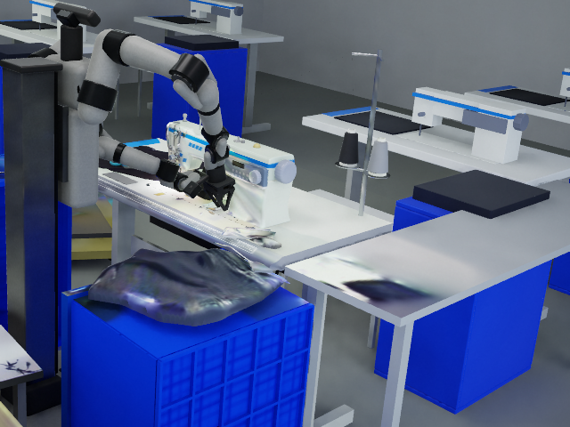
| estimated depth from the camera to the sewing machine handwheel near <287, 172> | 8.6 feet. |
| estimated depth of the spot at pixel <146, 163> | 9.0 feet. |
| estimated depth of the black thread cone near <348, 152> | 9.2 feet. |
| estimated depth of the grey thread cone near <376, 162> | 8.9 feet. |
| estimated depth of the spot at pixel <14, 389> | 7.7 feet. |
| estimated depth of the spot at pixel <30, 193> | 7.9 feet. |
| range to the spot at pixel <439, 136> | 13.2 feet. |
